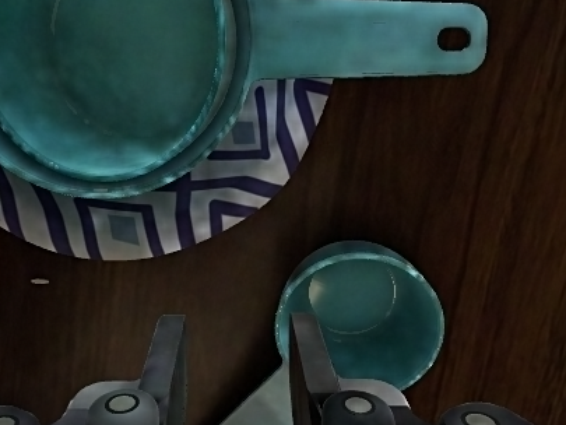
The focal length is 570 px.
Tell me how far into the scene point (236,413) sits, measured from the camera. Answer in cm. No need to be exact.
23 centimeters.
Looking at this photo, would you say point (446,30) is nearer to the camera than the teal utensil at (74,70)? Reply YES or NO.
NO.
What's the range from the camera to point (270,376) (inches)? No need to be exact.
9 inches.
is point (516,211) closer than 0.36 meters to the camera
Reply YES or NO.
YES.
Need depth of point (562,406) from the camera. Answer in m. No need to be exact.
0.27 meters.
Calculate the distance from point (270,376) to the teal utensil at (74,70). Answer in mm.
133 millimeters.
